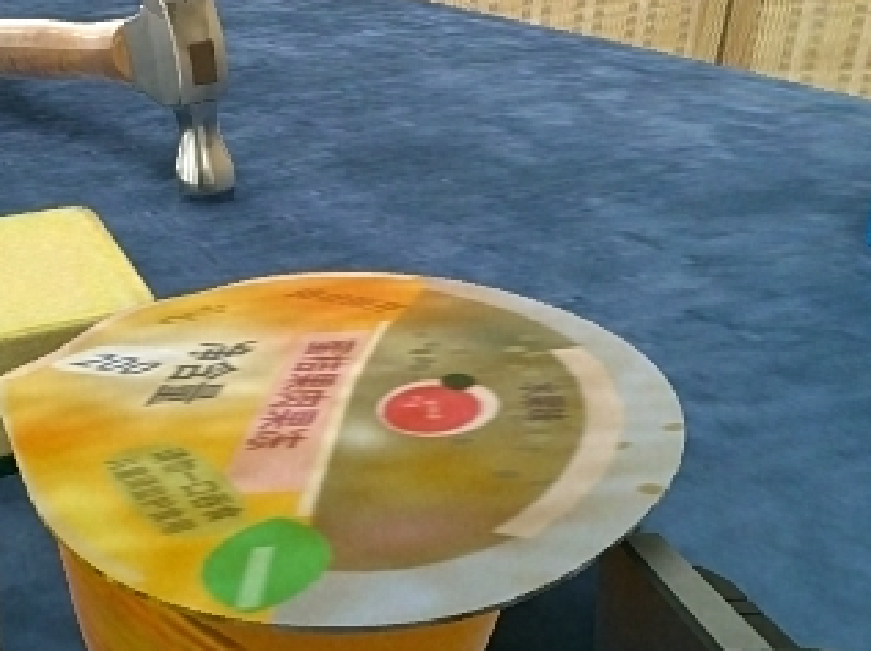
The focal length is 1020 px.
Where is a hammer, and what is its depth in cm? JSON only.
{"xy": [177, 6], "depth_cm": 33.0}
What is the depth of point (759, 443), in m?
0.210
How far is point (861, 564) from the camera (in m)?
0.175
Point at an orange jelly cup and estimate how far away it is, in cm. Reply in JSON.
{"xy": [210, 506], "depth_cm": 12.9}
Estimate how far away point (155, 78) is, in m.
0.348
